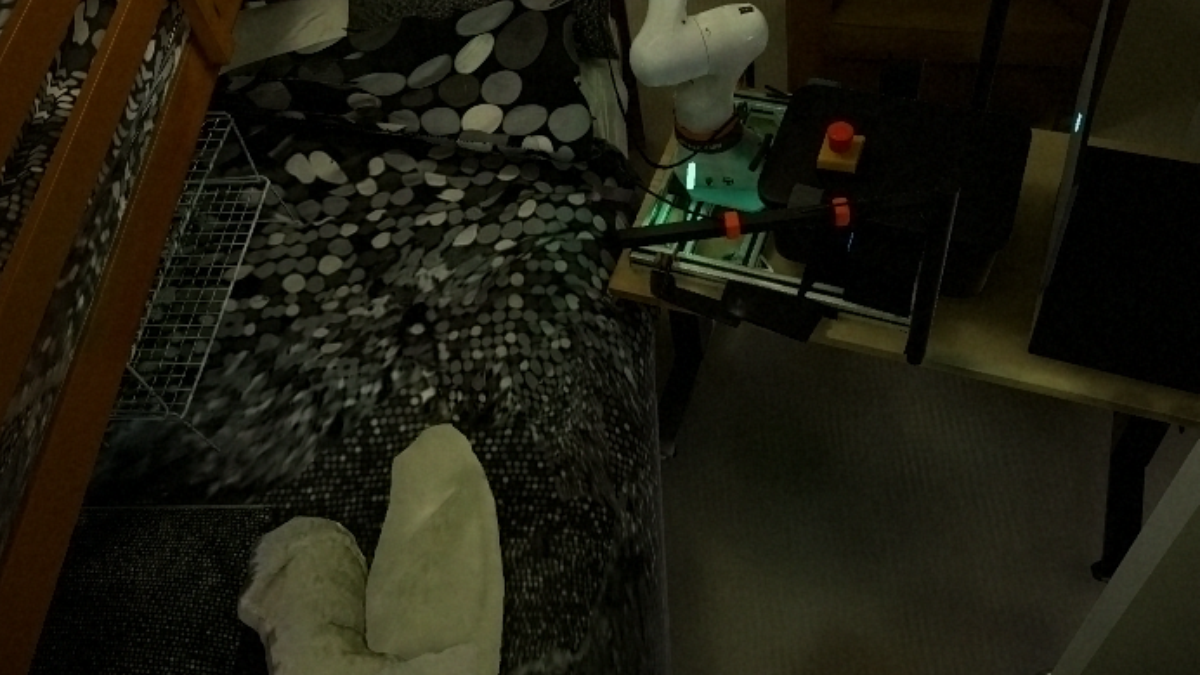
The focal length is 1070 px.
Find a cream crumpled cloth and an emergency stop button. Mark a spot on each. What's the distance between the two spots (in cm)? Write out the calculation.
Cream crumpled cloth: at (417, 587), depth: about 173.3 cm
Emergency stop button: at (838, 162), depth: about 189.5 cm
Offset in the image plane: about 100.1 cm
Depth offset = 189.5 - 173.3 = 16.2 cm
Straight-line distance = sqrt(offset in the image plane^2 + depth offset^2) = sqrt(100.1^2 + 16.2^2) = 101.4 cm
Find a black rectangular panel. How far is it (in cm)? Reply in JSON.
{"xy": [1136, 309], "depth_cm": 171.0}
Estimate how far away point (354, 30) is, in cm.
255.7
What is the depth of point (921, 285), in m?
1.732
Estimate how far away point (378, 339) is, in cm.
211.0
